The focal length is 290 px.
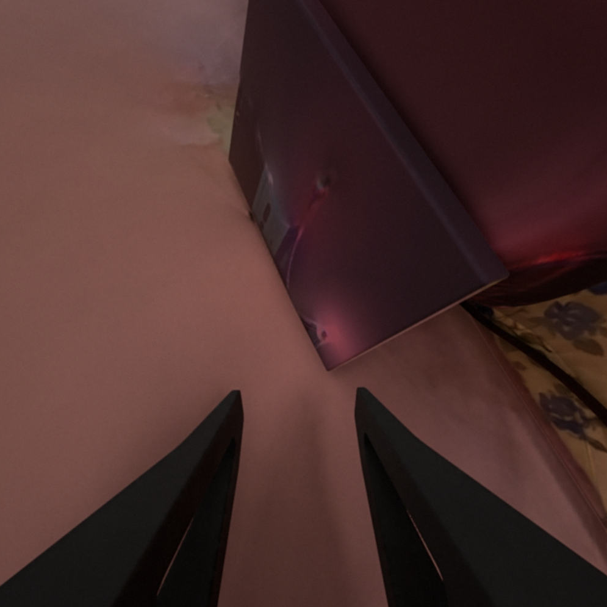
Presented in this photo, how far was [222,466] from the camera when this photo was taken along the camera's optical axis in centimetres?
8.9

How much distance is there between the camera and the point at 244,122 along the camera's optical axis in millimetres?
176

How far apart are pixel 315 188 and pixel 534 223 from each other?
0.083 m

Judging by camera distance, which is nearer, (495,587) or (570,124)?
(495,587)

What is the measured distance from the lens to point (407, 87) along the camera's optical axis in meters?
0.101

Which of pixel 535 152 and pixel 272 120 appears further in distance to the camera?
pixel 272 120

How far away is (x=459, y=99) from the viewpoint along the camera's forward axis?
8.8 cm

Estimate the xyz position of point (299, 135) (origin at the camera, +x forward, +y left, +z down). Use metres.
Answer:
(0.130, 0.002, -0.074)

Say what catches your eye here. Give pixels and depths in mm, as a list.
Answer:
- black power cord (535,355): 160 mm
- dark rectangular slab (376,255): 108 mm

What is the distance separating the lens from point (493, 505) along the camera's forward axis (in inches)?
1.98

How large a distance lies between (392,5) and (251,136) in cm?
9.5

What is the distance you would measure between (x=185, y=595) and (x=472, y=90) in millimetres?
154

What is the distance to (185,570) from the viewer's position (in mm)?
74

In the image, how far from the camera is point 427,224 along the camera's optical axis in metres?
0.086

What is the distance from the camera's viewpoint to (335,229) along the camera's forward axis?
0.411 ft

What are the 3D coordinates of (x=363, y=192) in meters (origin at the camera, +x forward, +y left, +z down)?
(0.106, -0.021, -0.040)

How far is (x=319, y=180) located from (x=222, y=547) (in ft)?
0.430

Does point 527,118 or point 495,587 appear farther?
point 527,118
